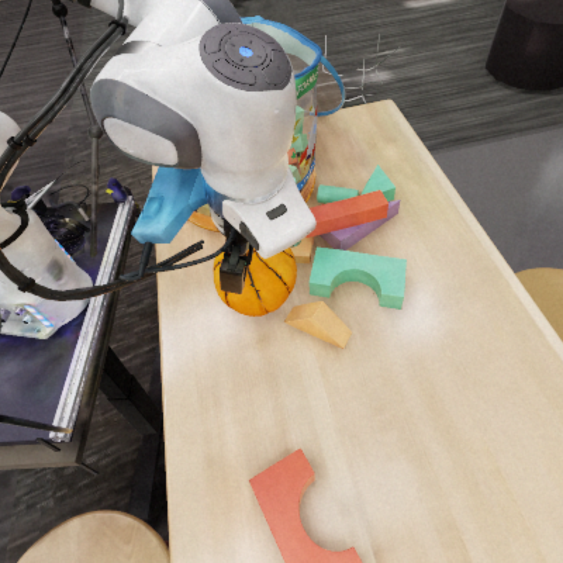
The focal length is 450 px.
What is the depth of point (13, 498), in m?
1.47
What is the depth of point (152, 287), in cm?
197.8
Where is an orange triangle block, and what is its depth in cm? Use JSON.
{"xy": [307, 315], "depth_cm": 68.3}
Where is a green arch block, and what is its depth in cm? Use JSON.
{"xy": [390, 283], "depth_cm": 71.4}
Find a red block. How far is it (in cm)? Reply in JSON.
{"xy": [355, 209], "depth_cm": 77.9}
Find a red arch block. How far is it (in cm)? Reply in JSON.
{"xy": [277, 494], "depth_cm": 53.7}
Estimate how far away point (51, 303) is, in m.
0.83
